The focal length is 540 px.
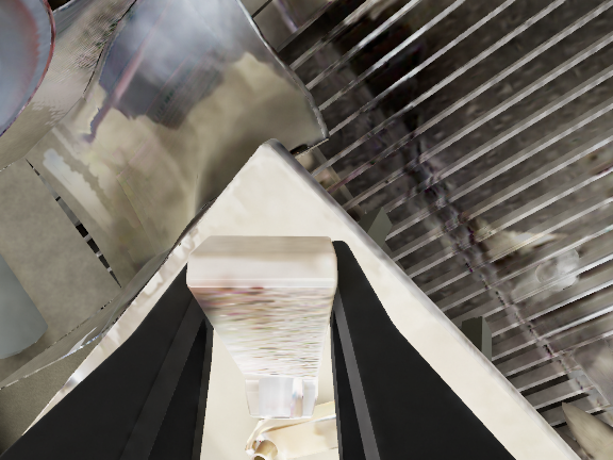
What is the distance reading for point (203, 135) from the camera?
545 millimetres

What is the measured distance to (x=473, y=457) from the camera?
0.063 meters

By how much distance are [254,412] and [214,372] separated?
23.7 cm

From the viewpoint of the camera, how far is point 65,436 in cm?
6.9

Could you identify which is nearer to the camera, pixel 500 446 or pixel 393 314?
pixel 500 446

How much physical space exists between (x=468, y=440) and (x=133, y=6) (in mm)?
517

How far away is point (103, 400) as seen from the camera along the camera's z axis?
0.075m

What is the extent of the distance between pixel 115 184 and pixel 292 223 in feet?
1.317

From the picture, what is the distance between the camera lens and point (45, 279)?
2.302 ft

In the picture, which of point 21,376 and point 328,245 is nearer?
point 328,245

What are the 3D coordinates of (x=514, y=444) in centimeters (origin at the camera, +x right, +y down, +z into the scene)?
(13.9, 14.3, 36.3)

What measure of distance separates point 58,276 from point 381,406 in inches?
28.25

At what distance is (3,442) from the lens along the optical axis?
119.0 cm

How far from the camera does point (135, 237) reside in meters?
0.677

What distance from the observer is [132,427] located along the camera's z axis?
71 mm

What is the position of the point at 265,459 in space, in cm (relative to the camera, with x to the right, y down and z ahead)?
(-3.0, 16.7, 39.3)

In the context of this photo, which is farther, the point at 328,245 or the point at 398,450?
the point at 328,245
